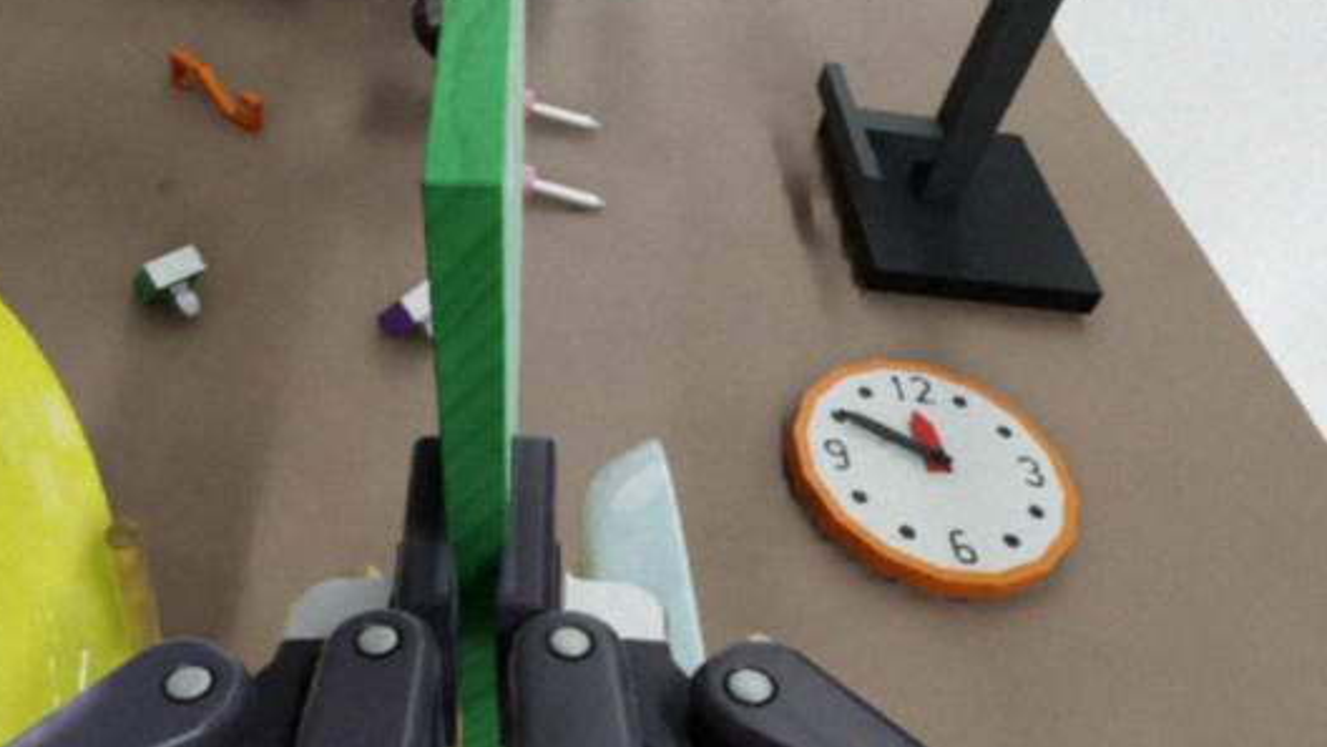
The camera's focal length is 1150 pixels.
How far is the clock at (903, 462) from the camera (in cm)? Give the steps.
True span ~ 12.7 cm
Edges: (804, 396), (1055, 563)
Span in pixels = sqrt((1055 - 804)**2 + (563 - 396)**2) = 301 px
Depth = focal length * true span / span in pixels = 1150 * 12.7 / 301 = 48.5 cm
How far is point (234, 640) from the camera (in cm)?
42.3
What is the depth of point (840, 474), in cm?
50.6
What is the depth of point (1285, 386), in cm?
61.3
